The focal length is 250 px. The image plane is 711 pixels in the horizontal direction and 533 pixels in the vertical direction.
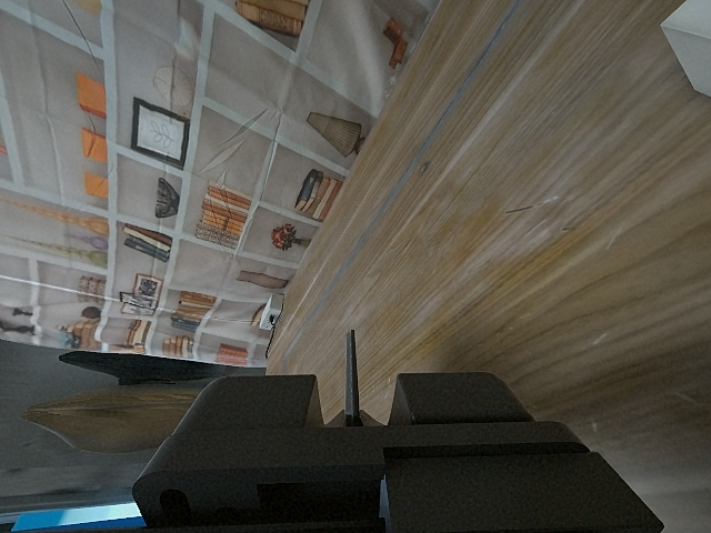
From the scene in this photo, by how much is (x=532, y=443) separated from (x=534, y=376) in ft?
0.555

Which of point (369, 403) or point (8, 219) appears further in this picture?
point (8, 219)

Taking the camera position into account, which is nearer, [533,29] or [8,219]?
[533,29]

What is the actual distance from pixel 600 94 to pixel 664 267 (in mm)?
130

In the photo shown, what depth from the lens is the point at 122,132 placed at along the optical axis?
1.715 ft

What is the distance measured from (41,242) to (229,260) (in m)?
0.448

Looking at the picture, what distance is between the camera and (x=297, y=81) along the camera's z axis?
0.504 metres

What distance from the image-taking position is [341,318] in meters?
0.448

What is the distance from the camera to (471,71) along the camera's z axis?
30.7 cm

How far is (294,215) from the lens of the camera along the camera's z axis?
0.706 m

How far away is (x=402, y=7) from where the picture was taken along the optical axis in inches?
17.74

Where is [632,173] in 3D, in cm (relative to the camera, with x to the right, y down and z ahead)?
(16.4, -5.5, 14.8)

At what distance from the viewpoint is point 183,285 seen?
808mm

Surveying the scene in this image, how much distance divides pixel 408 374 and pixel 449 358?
0.206m

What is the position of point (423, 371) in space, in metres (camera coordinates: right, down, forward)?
(0.068, 0.104, 0.249)

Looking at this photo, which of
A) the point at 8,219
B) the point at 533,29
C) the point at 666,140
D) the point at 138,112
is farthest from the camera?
the point at 8,219

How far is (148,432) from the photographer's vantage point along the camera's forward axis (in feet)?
4.473
